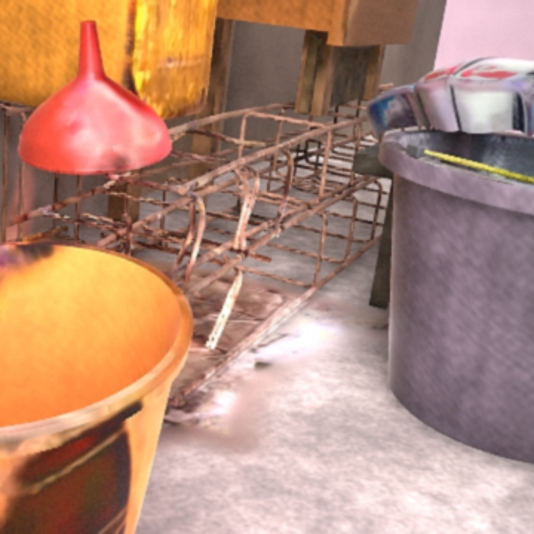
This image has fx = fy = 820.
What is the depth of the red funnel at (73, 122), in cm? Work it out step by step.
Real size ~ 12.1 cm
Opposite edges: (20, 159), (125, 87)
Size in pixels = sqrt((125 - 20)**2 + (159 - 87)**2) = 127 px
Distance from the camera = focal length * real size / size in pixels = 820 * 12.1 / 127 = 78.1 cm
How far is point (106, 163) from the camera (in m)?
0.75
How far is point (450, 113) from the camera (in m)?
0.81
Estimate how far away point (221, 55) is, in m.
1.51
